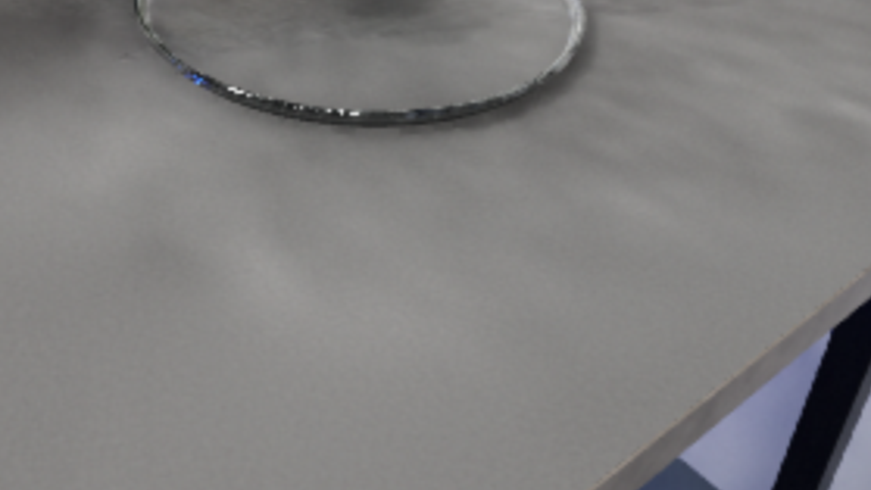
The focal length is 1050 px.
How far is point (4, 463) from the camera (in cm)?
32.3
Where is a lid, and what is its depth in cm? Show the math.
Location: (485, 14)
Edges: (135, 6), (583, 6)
Size in the image = 583 - 135 = 448 px
Physical size ≈ 23.4 cm
Depth = focal length · physical size / size in the image = 1050 · 23.4 / 448 = 54.8 cm
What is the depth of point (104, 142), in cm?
45.9
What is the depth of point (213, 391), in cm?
35.6
